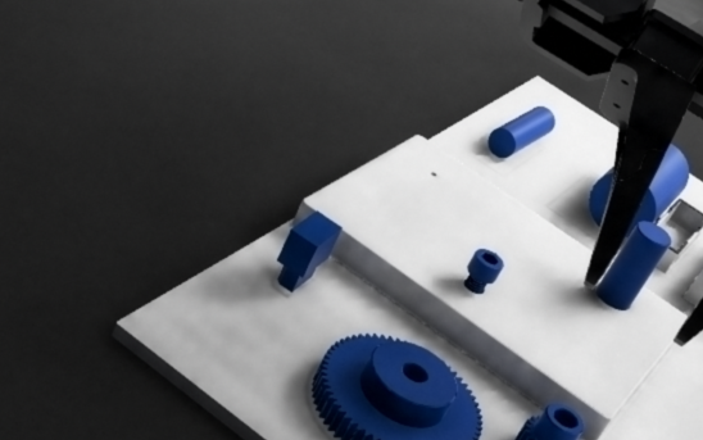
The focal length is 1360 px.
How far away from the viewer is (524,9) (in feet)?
1.637

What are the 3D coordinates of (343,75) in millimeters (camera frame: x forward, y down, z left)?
(703, -75, 4)

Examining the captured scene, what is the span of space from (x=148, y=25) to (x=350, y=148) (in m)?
0.118

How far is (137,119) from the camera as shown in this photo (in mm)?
593

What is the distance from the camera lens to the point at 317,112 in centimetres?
66.1

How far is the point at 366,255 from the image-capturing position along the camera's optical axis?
0.546 m

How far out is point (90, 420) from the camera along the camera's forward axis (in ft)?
1.436

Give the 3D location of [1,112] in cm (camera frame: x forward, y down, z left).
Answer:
(55.7, -4.4, 14.3)

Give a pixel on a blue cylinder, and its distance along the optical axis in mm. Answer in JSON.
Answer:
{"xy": [645, 235], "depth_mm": 565}

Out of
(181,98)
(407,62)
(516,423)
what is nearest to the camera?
(516,423)

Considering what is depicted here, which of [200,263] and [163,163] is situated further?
[163,163]

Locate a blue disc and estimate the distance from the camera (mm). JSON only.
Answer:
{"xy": [373, 379], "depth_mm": 471}

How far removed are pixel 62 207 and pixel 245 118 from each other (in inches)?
5.16

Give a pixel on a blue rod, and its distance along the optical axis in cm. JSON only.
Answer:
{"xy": [536, 123], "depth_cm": 69.6}

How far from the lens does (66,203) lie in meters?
0.525

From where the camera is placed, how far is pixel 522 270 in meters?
0.577

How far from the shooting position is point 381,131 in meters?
0.670

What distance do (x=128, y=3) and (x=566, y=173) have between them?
23.6 centimetres

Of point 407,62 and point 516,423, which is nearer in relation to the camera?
point 516,423

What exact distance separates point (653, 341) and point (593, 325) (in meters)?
0.029
